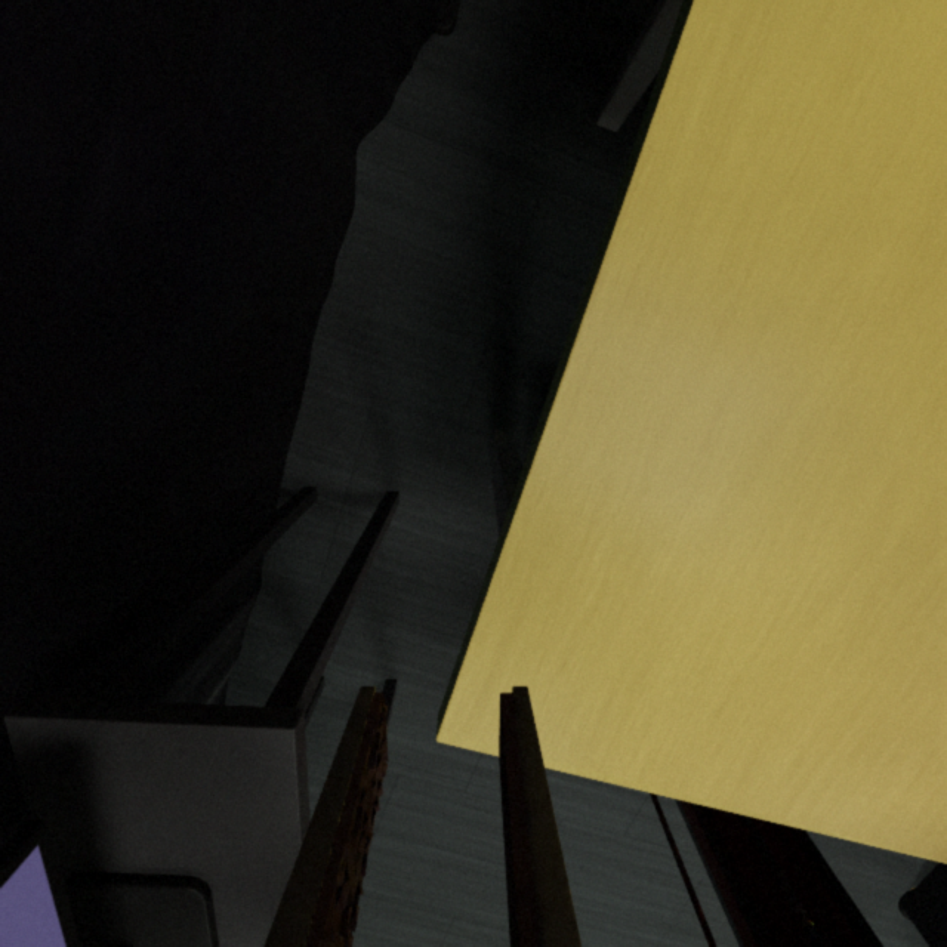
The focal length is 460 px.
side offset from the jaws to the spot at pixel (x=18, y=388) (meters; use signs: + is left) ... 0.334
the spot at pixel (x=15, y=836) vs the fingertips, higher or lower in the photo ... lower
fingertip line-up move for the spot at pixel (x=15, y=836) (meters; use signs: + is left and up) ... (0.310, -0.245)
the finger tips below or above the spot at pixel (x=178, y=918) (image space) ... above
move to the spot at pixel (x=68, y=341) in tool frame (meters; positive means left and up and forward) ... (0.321, 0.081, 0.303)
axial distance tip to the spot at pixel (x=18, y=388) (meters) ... 0.262
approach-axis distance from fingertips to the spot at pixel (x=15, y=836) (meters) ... 0.144
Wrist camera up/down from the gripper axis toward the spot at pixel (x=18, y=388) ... up
